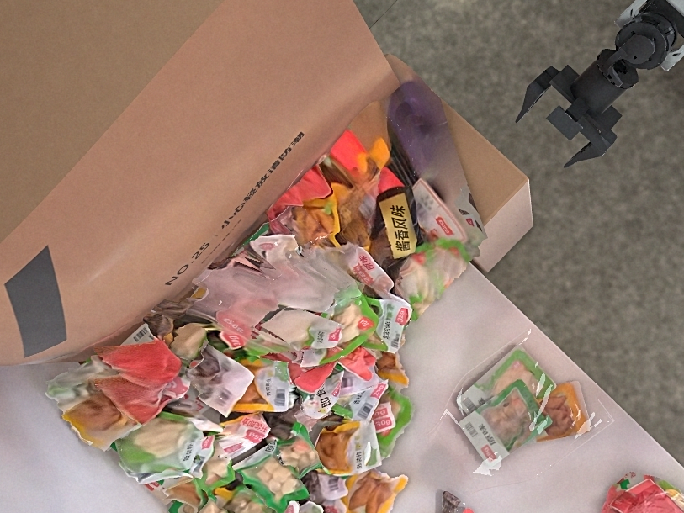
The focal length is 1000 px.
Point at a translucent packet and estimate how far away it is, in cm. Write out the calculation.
Pixel: (225, 372)
Endpoints: (191, 362), (242, 395)
Span in the image = sqrt((242 - 191)**2 + (395 - 362)**2) = 61 px
True span ~ 9.2 cm
Distance = focal length * true span / span in the image = 1000 * 9.2 / 61 = 150.8 cm
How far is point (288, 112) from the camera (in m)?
1.399
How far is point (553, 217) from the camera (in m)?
2.344
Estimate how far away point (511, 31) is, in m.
2.454
